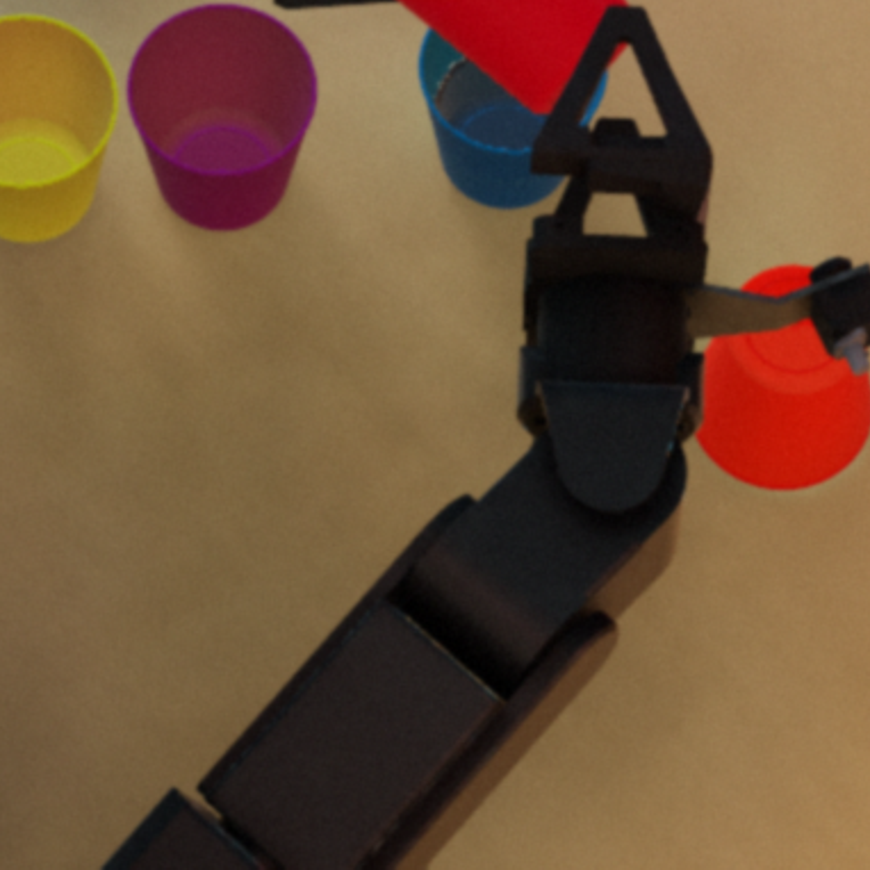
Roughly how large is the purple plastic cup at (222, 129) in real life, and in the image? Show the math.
Real size ≈ 9.7 cm
Edges: (222, 4), (222, 230)
Apparent size = 230 - 4 = 226 px
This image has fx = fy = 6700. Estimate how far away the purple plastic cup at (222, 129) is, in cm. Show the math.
Distance from the camera = focal length * real size / apparent size = 6700 * 9.7 / 226 = 287.6 cm
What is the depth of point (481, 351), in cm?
275.1
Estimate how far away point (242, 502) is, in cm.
272.0
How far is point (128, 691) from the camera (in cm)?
268.6
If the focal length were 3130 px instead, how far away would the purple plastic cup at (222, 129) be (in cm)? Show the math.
Distance from the camera = focal length * real size / apparent size = 3130 * 9.7 / 226 = 134.3 cm
